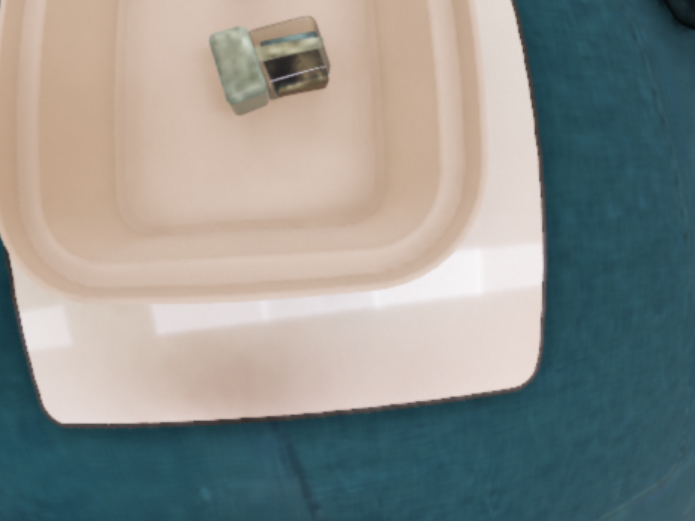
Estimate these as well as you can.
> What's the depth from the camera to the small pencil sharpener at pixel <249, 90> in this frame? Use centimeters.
approximately 11.8cm
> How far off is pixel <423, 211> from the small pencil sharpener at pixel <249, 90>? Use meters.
approximately 0.062m
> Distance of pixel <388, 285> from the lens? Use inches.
approximately 3.7in
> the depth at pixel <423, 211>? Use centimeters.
approximately 10.9cm
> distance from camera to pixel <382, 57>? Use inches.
approximately 5.4in
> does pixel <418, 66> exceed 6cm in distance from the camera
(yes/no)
yes
